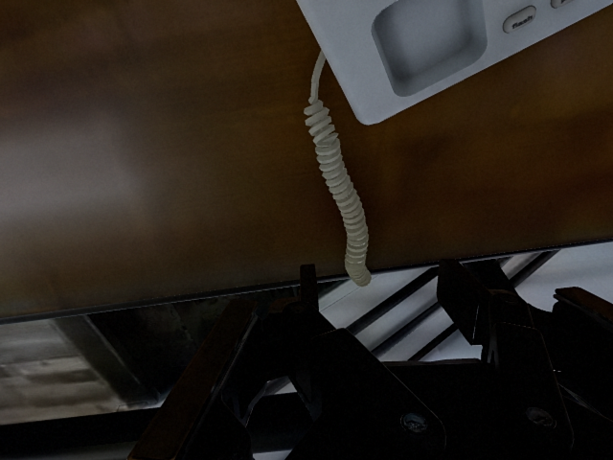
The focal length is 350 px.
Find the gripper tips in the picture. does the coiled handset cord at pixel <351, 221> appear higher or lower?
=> In the picture, the coiled handset cord at pixel <351, 221> appears higher than the gripper tips.
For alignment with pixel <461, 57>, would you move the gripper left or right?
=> For pixel <461, 57>, it's right.
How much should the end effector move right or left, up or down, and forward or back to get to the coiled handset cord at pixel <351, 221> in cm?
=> 0.6 centimeters left, 1.5 centimeters up and 4.0 centimeters forward from the fingertips.
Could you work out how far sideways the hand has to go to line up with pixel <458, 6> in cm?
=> Around 2.8 centimeters right.
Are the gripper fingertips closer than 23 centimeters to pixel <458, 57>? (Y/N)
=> Y.
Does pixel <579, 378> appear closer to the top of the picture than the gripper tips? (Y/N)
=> N.
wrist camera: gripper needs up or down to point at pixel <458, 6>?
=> It's up.
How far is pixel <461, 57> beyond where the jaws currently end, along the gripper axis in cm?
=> About 1.3 centimeters.
